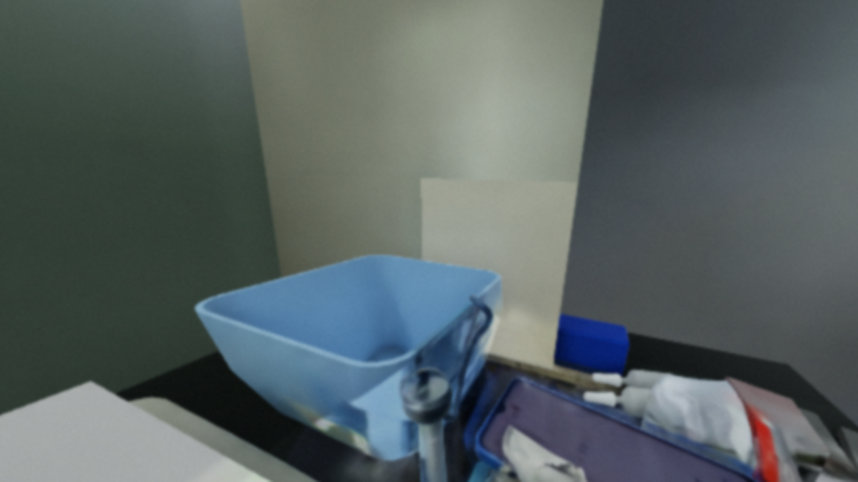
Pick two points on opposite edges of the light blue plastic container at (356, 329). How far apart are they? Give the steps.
Physical span ≈ 19.7 cm
Edge pixels: (207, 330), (480, 371)
Span in pixels = √((480 - 207)² + (371 - 330)²) = 276 px
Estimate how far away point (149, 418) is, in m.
0.117
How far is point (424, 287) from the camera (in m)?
0.293
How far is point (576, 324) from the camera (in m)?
0.325
